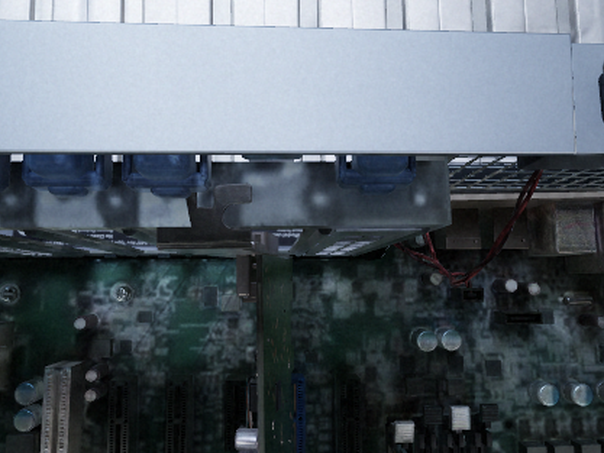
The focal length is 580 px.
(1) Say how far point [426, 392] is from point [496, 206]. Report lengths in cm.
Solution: roughly 7.5 cm
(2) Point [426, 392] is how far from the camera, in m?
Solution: roughly 0.221 m
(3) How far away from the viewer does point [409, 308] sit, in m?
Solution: roughly 0.224 m
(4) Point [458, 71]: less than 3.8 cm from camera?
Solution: no
